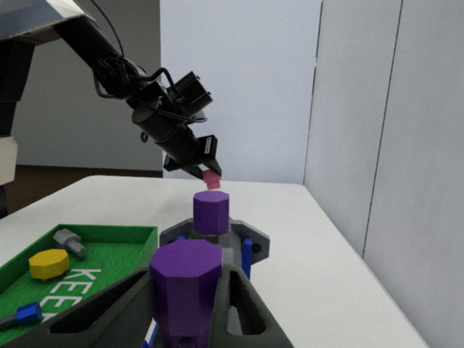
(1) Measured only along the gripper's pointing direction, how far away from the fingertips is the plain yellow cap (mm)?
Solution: 229 mm.
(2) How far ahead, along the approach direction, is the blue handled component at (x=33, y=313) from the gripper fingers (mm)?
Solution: 157 mm.
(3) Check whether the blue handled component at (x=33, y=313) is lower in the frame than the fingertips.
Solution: Yes.
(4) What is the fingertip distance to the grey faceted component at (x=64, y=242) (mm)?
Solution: 359 mm.
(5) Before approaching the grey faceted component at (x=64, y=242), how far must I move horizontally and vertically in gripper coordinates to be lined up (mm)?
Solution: 209 mm to the left; 76 mm down.
